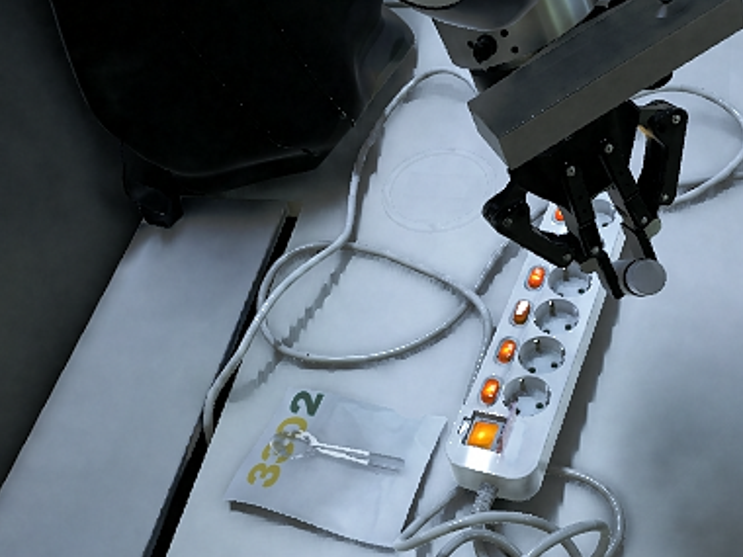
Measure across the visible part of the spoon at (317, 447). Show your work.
Actual size: about 11.4 cm
Edges: (269, 441), (400, 458)
Size in the image = sqrt((400 - 269)^2 + (458 - 441)^2) = 132 px
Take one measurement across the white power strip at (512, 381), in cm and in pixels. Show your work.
Actual size: about 7.7 cm
Edges: (479, 370), (568, 401)
Size in the image = sqrt((568 - 479)^2 + (401 - 370)^2) = 94 px
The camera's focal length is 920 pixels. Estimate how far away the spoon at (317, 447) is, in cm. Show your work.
Depth = focal length * actual size / size in the image = 920 * 11.4 / 132 = 79.5 cm
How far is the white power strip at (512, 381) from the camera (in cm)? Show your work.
Depth = focal length * actual size / size in the image = 920 * 7.7 / 94 = 75.4 cm
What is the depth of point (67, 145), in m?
0.85
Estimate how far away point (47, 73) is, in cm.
81.6
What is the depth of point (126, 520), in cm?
75.9
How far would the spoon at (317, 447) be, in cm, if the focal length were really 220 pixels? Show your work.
Depth = focal length * actual size / size in the image = 220 * 11.4 / 132 = 19.0 cm
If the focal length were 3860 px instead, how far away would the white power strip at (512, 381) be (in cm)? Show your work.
Depth = focal length * actual size / size in the image = 3860 * 7.7 / 94 = 316.2 cm
